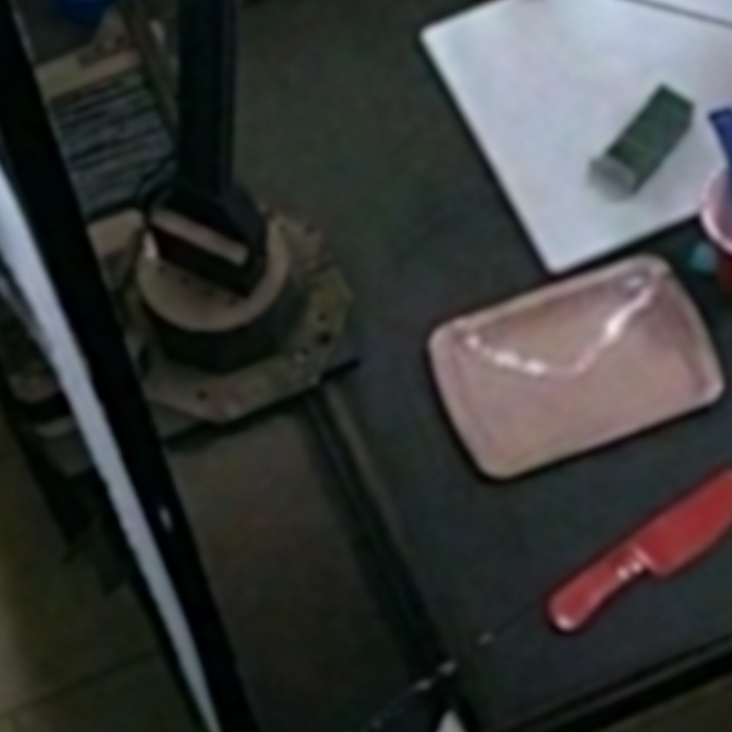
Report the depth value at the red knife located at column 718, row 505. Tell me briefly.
Looks like 187 centimetres.
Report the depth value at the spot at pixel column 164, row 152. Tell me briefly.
Estimated at 207 centimetres.
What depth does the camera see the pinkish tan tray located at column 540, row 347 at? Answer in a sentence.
I'd say 195 centimetres.
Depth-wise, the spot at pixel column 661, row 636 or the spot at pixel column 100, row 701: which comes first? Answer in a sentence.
The spot at pixel column 661, row 636 is in front.
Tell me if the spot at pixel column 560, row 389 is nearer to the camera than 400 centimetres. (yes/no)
Yes
